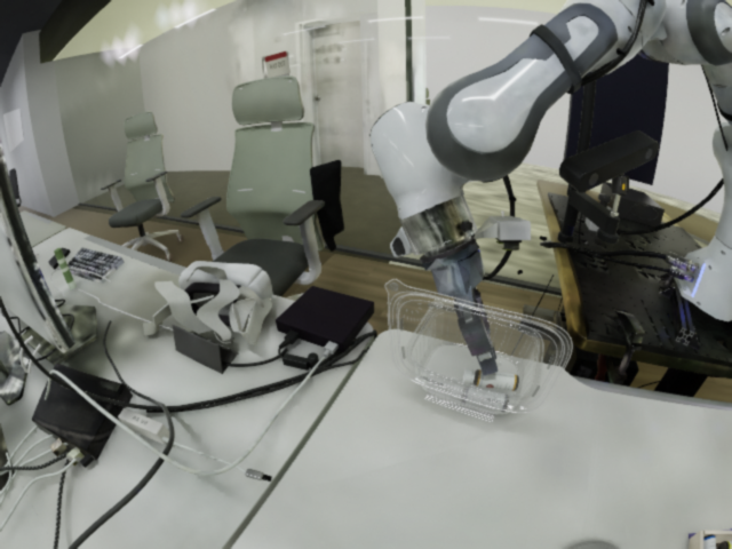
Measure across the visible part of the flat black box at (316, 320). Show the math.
Real size ≈ 14.0 cm
Endpoints: (281, 314), (362, 329)
Apparent size = sqrt((362 - 281)^2 + (329 - 314)^2) = 82 px
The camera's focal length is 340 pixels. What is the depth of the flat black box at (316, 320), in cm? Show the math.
Depth = focal length * real size / apparent size = 340 * 14.0 / 82 = 58.0 cm
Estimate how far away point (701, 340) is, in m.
0.410
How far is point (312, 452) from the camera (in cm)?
36.3
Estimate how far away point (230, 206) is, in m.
1.510
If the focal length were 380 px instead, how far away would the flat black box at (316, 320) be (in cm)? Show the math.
Depth = focal length * real size / apparent size = 380 * 14.0 / 82 = 64.9 cm
